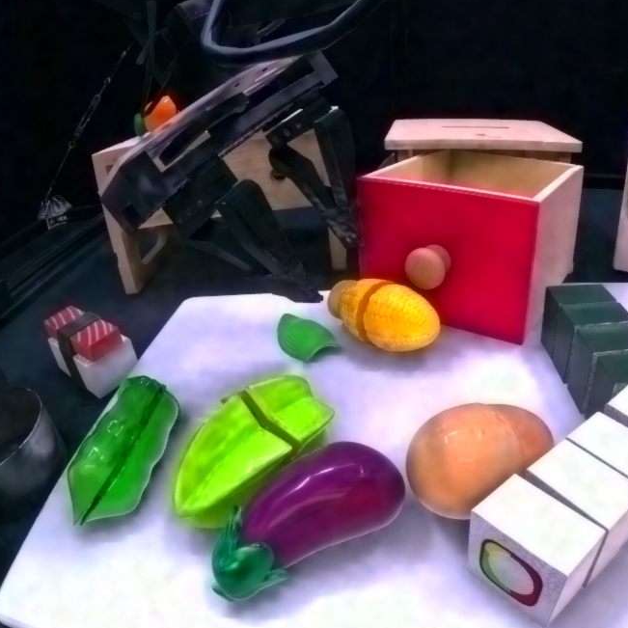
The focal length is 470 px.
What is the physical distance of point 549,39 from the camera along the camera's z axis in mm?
510

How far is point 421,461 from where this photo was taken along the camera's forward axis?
0.491 feet

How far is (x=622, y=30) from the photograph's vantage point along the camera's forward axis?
47.5cm

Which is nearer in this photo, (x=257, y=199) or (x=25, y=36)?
(x=257, y=199)

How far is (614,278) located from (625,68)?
40.9 cm

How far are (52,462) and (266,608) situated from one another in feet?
0.47

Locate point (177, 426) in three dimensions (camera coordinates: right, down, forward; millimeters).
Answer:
(-73, 57, 238)

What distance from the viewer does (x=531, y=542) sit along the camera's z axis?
0.362 ft

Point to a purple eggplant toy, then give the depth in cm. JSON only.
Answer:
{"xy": [248, 558], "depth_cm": 13.9}

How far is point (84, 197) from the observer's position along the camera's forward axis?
0.74m

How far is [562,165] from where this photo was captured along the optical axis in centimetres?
29.8

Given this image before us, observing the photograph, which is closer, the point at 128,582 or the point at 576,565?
the point at 576,565

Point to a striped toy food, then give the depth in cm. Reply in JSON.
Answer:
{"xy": [87, 354], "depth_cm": 26.8}

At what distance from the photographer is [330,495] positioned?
0.15 m

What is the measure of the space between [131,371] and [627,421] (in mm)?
275

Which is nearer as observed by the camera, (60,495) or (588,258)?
(60,495)

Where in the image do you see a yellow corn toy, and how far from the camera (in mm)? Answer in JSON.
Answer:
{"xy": [384, 324], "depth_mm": 250}

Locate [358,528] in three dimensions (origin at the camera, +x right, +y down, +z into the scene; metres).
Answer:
(0.012, 0.072, 0.148)

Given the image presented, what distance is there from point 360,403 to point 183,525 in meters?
0.10

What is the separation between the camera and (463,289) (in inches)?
10.43
